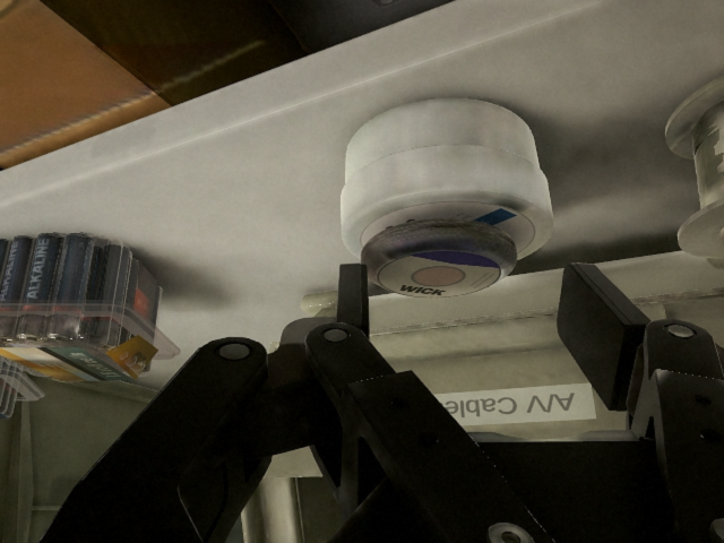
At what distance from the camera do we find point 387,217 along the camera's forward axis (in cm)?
15.4

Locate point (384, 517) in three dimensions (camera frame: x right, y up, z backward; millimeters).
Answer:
(3, -32, -76)

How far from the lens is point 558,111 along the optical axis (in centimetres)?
16.0

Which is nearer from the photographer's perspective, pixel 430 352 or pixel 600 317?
pixel 600 317

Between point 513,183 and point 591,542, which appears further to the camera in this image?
point 513,183

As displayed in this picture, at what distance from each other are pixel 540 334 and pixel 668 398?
11.3 centimetres

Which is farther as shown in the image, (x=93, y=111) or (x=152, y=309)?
(x=93, y=111)

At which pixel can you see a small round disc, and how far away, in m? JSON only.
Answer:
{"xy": [447, 250], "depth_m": 0.148}

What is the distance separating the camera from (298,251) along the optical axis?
0.246 metres

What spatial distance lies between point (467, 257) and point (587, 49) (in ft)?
0.185

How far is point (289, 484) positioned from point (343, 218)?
119 mm

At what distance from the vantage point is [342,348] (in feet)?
0.360

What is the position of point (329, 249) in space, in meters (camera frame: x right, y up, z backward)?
(-0.013, 0.009, -0.244)

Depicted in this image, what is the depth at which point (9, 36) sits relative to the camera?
28.9 cm

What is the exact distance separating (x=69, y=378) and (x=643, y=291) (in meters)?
0.239

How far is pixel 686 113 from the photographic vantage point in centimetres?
15.7

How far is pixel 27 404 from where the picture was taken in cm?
40.7

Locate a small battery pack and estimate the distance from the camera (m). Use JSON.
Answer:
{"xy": [103, 310], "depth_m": 0.212}

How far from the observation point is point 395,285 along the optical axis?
0.170 meters
